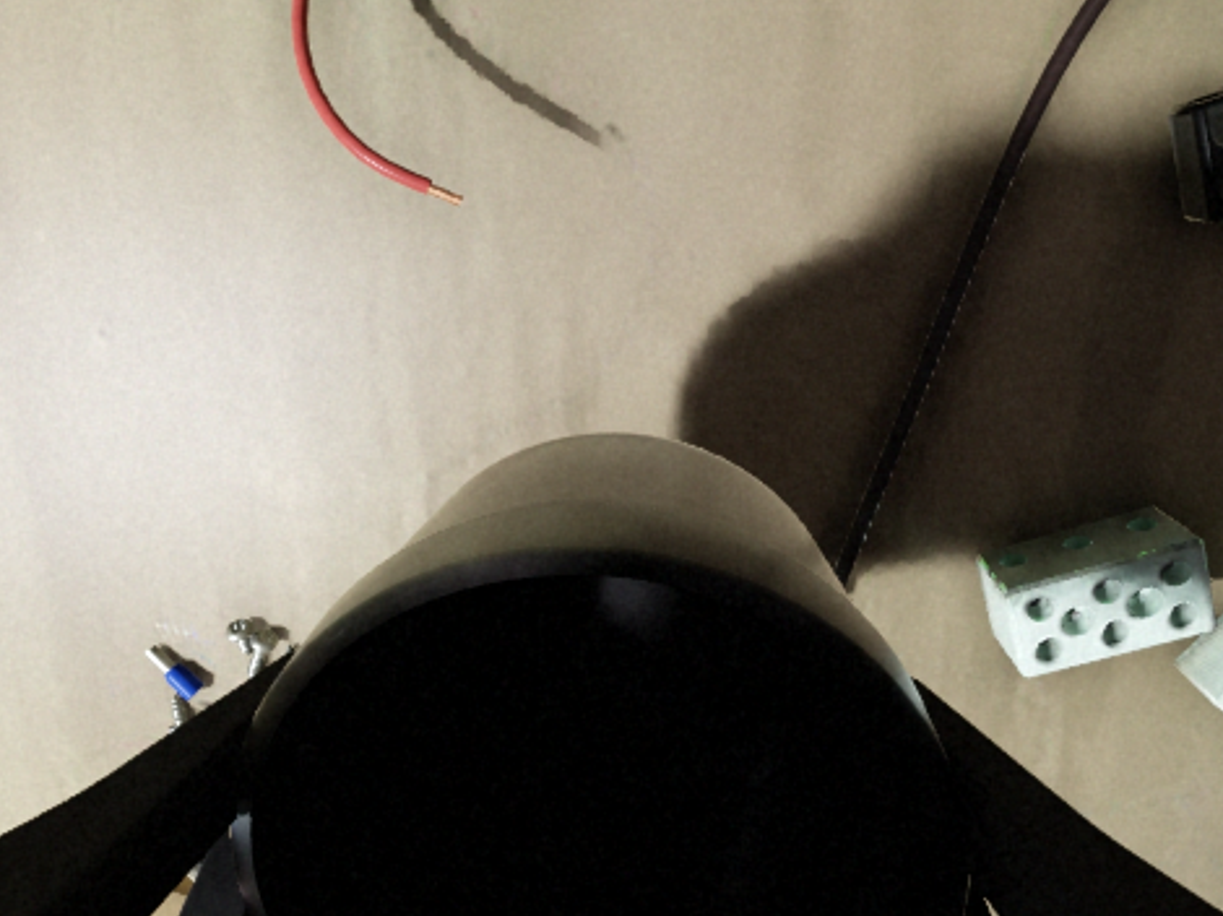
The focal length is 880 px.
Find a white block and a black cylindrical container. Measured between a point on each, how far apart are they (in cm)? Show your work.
White block: at (1096, 589), depth ≈ 17.6 cm
Black cylindrical container: at (618, 815), depth ≈ 13.7 cm
Offset across the image ≈ 10.1 cm
Depth offset = 17.6 − 13.7 = 3.9 cm
Distance = √(offset across the image² + depth offset²) = √(10.1² + 3.9²) = 10.8 cm
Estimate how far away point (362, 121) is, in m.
0.168
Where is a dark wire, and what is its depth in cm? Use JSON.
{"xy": [909, 402], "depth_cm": 17.4}
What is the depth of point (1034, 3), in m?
0.156
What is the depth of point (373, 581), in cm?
8.3
